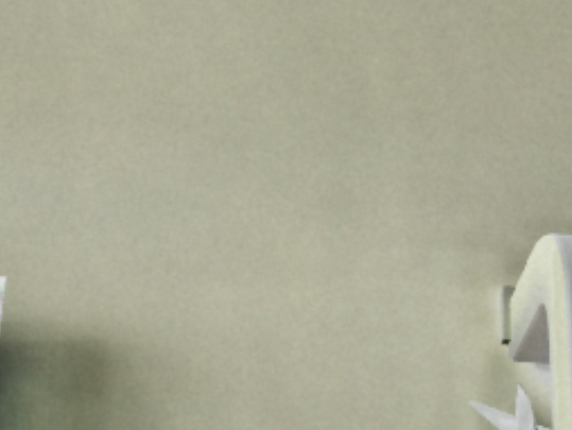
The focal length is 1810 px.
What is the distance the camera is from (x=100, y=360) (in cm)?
20.7

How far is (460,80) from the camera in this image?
0.755 feet

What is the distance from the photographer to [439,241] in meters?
0.218

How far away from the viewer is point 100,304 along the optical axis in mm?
211

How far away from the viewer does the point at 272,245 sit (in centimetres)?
21.6

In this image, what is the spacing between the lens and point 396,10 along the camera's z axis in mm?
235

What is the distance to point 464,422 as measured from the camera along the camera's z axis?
20.6 cm

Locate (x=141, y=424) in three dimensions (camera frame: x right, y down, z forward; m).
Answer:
(-0.016, 0.024, 0.203)

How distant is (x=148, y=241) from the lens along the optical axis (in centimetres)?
21.5

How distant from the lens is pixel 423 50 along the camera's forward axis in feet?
0.761
